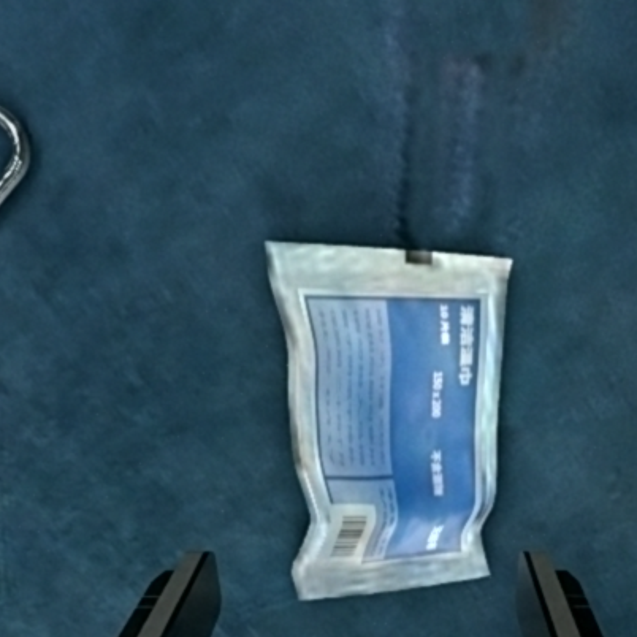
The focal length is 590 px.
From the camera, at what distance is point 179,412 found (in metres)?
0.238

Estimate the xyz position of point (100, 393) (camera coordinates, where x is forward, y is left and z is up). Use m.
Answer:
(0.241, 0.083, -0.031)

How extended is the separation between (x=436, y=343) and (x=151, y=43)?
139mm

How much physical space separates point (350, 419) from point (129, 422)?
0.295 feet

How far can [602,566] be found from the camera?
219 millimetres

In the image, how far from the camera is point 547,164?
0.706ft

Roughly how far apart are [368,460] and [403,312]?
0.055 meters

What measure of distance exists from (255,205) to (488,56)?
9.5 centimetres

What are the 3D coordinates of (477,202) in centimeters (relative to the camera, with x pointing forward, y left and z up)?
(21.9, -5.8, 4.0)

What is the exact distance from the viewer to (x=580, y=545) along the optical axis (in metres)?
0.220

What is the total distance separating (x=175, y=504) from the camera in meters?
0.241

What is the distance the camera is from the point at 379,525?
21.7 centimetres

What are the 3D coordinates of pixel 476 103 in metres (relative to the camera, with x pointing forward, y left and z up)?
(0.217, -0.056, 0.072)

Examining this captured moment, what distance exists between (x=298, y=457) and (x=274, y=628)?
0.082m

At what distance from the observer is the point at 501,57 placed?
216mm

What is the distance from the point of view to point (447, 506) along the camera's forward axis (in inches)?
8.28

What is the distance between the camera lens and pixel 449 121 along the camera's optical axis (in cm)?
21.9
